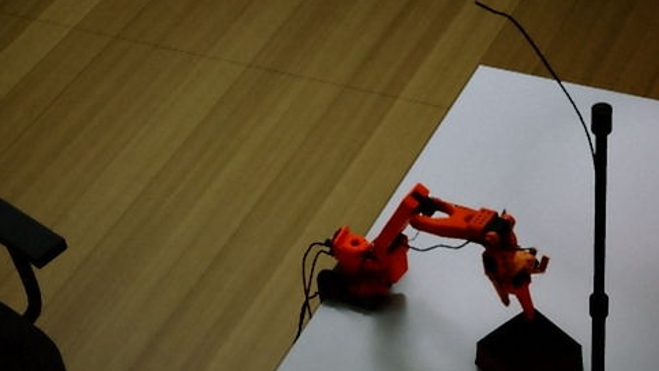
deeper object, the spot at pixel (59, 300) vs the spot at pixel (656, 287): spot at pixel (59, 300)
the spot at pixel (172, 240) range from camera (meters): 3.6
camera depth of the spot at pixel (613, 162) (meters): 2.5
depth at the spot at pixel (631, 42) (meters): 4.0
